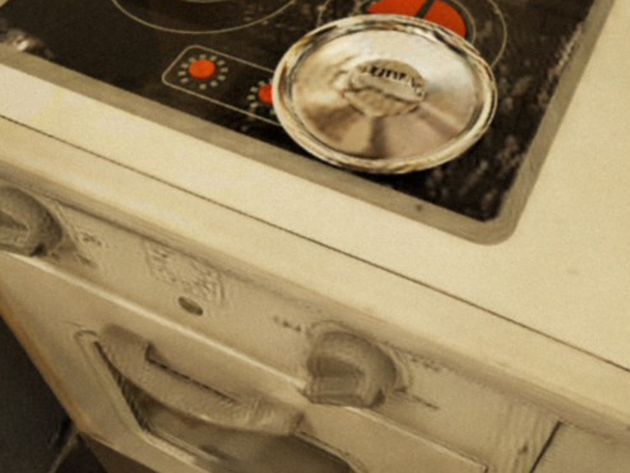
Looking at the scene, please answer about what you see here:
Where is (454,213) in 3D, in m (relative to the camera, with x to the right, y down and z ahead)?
(0.055, -0.009, 0.309)

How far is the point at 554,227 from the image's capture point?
12.15 inches

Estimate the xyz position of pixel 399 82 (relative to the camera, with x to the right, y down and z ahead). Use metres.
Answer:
(0.037, -0.067, 0.338)

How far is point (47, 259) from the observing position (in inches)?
17.16

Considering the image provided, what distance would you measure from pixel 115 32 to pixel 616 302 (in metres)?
0.258

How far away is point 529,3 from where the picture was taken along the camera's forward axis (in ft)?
1.253

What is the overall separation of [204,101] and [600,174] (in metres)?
0.174

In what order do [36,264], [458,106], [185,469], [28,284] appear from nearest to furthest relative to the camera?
[458,106] → [36,264] → [28,284] → [185,469]

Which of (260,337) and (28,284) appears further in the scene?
(28,284)

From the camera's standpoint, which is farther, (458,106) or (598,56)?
(598,56)

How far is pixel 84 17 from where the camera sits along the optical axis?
0.384m

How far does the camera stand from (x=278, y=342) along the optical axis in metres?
0.374

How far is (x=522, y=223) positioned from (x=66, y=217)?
0.213m

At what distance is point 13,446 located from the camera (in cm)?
86.1

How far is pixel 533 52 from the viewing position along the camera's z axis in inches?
14.22

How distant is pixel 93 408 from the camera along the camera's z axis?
2.094ft

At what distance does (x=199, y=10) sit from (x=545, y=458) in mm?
263
